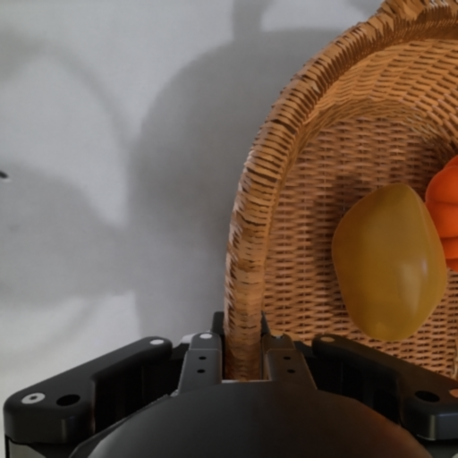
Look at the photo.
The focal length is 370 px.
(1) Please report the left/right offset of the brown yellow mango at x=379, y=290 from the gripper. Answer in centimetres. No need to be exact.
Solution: 8 cm right, approximately.
